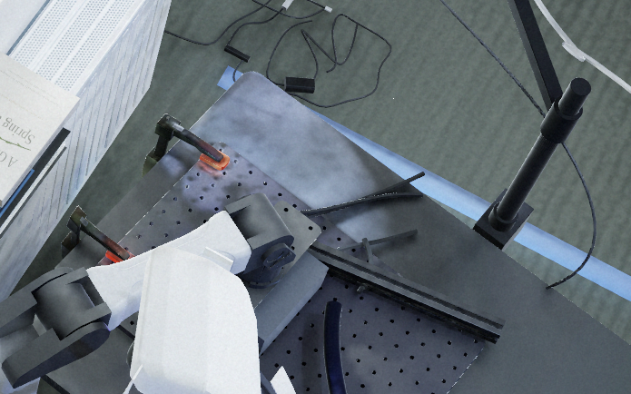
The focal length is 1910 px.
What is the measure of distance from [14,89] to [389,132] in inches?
40.30

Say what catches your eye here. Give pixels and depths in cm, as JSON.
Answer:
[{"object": "white faceted shell", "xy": [197, 303], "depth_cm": 200.0}]

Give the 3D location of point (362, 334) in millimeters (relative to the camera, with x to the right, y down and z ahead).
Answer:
(61, 178, 2468)

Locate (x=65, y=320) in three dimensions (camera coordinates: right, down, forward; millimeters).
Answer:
(-282, 140, 2155)

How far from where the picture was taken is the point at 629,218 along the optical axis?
358.5 centimetres

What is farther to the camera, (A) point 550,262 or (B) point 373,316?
(A) point 550,262

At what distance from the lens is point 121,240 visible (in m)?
2.47

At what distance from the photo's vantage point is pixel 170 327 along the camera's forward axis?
1990 mm

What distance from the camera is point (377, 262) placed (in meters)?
2.53

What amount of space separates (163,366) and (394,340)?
0.57 meters

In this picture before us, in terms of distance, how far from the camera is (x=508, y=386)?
2485 mm

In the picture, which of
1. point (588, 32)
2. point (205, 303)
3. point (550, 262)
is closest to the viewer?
point (205, 303)

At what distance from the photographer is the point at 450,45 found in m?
3.71

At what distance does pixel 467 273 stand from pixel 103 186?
3.336 ft

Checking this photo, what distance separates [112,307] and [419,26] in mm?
1664

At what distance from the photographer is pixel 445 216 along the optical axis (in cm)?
260.1

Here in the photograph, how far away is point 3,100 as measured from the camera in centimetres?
270.8

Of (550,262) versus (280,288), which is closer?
(280,288)
